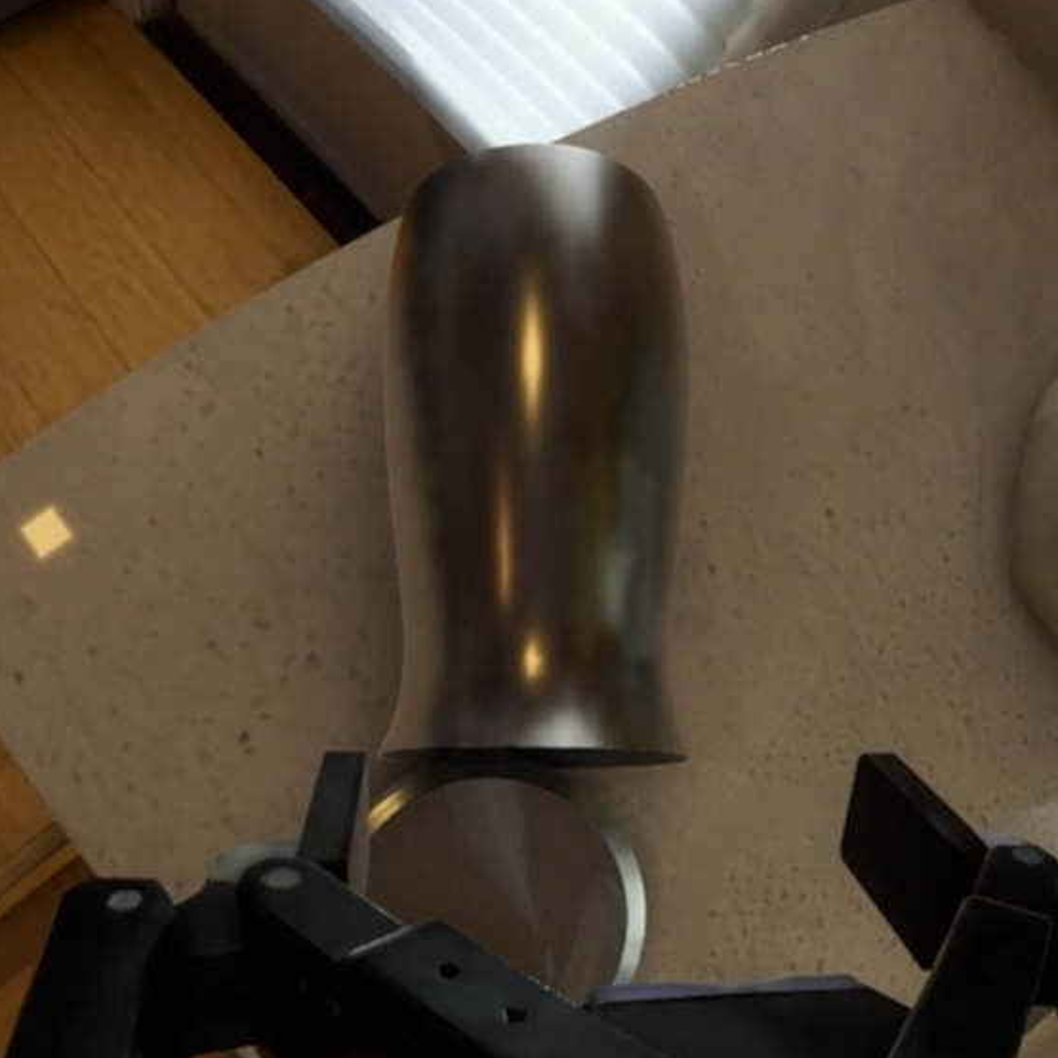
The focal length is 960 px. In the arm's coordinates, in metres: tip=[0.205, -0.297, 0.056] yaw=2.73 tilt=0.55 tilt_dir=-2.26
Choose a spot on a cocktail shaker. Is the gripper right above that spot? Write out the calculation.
Cocktail shaker: at (532, 412)
Where the gripper would land: (487, 796)
Offset right in the image ≈ -0.005 m, ignoring height (the point only appears right of the landing spot because of the viewpoint)
Offset up in the image ≈ 0.083 m
Image right, in the arm's axes = (cos(yaw), sin(yaw)) = (cos(2.73), sin(2.73)) = (-0.916, 0.400)
Image up, in the arm's axes = (-sin(yaw), cos(yaw)) = (-0.400, -0.916)
Move = offset right × image right + offset up × image up = -0.005 × (-0.916, 0.400) + 0.083 × (-0.400, -0.916) = (-0.029, -0.078) m
Target = tip + move = (0.205, -0.297) + (-0.029, -0.078) = (0.176, -0.375) m
Distance to move = √((-0.029)² + (-0.078)²) = 0.083 m
Lined up (within 0.02 m)? 0.083 ≥ 0.02, so no
